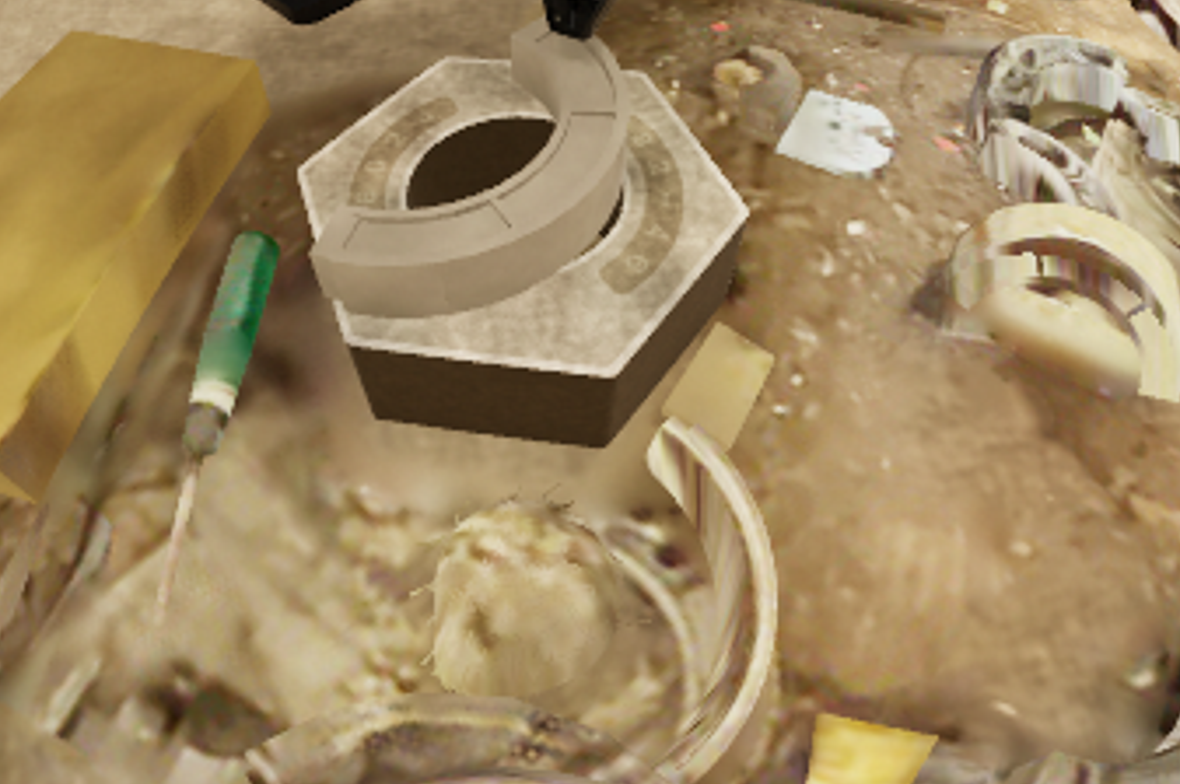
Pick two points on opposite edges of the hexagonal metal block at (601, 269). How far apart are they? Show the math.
Actual size: about 12.8 cm
Opposite edges: (408, 423), (721, 174)
Size in the image = sqrt((721 - 408)^2 + (423 - 174)^2) = 400 px
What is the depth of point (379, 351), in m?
0.229
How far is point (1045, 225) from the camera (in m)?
0.247
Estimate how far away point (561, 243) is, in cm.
23.4
